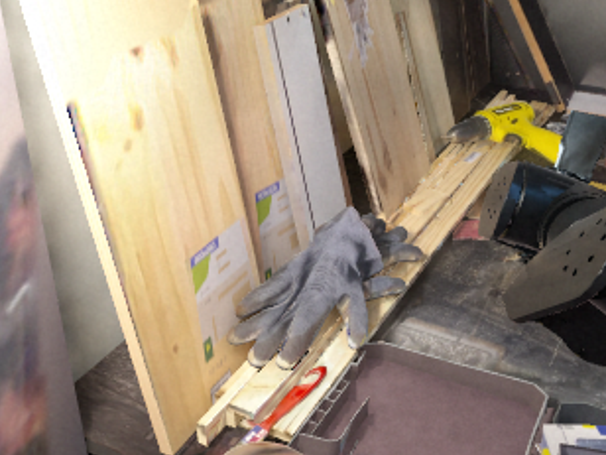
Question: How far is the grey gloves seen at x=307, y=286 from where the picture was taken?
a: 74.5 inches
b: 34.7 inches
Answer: b

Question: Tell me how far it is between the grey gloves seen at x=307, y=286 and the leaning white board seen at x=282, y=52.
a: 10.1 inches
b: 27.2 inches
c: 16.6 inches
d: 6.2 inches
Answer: a

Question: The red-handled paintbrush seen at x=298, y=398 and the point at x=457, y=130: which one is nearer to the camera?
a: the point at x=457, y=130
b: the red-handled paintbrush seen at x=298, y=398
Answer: b

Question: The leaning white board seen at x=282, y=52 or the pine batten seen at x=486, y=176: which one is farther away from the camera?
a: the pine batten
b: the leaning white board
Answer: a

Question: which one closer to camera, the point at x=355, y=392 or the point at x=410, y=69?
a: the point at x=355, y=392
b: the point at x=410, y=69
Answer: a

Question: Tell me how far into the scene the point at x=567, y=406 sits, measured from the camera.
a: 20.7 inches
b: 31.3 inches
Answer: b

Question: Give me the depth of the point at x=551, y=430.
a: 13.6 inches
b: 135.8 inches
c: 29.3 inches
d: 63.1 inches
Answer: c

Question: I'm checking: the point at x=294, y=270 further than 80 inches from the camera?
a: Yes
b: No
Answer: b

